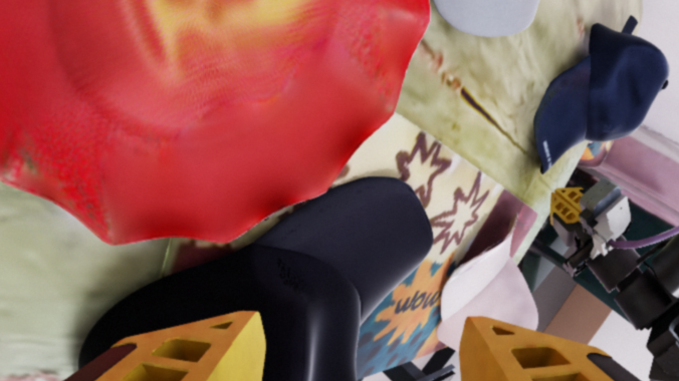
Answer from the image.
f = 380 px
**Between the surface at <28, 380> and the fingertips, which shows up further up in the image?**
In the image, the fingertips appear further up.

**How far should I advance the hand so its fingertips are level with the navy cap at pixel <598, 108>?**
34 centimetres from the fingertips.

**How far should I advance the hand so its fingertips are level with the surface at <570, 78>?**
35 centimetres from the fingertips.

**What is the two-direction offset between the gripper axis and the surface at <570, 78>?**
You'd move 24 centimetres to the right and 3 centimetres up.

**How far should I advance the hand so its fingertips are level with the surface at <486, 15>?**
19 centimetres from the fingertips.

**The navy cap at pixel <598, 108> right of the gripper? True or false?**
True.

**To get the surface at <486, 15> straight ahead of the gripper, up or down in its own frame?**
You'd move up.

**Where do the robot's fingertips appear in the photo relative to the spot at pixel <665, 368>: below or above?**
In the photo, the robot's fingertips are above the spot at pixel <665, 368>.

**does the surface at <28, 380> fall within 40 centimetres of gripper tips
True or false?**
True.

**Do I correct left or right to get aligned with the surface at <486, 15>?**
Right, as far as I can tell.

